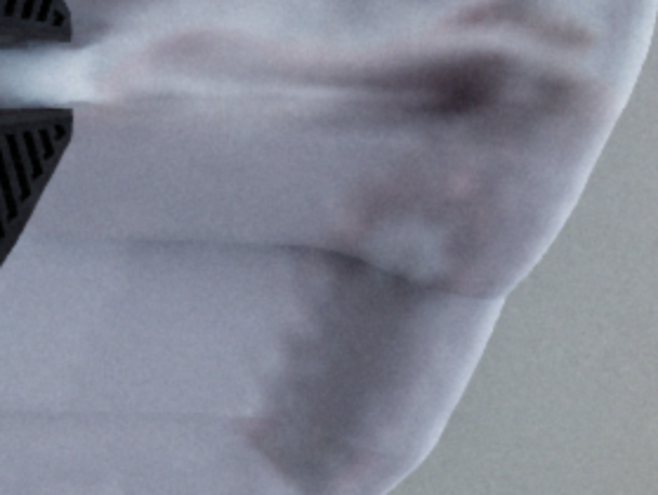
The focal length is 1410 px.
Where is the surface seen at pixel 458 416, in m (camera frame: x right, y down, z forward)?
(0.043, 0.056, 0.468)

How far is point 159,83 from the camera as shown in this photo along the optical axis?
218 millimetres

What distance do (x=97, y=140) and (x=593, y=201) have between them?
231 millimetres

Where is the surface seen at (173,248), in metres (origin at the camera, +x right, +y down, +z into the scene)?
(-0.034, 0.000, 0.313)

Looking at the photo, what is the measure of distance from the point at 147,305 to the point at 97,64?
0.384ft

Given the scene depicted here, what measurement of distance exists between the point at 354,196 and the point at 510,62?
0.201 ft

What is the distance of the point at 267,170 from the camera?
0.267m

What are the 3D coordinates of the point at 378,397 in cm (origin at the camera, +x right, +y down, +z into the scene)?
(1.2, 3.5, 33.2)

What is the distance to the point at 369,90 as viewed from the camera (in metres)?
0.234

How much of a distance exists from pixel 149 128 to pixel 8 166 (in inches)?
2.16

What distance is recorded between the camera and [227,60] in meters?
0.220

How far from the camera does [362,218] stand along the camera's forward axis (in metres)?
0.289

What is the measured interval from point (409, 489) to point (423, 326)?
0.171 m

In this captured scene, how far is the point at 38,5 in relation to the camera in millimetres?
198

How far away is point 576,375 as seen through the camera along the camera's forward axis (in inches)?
18.42

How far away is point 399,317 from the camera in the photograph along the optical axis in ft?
1.042

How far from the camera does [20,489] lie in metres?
0.372
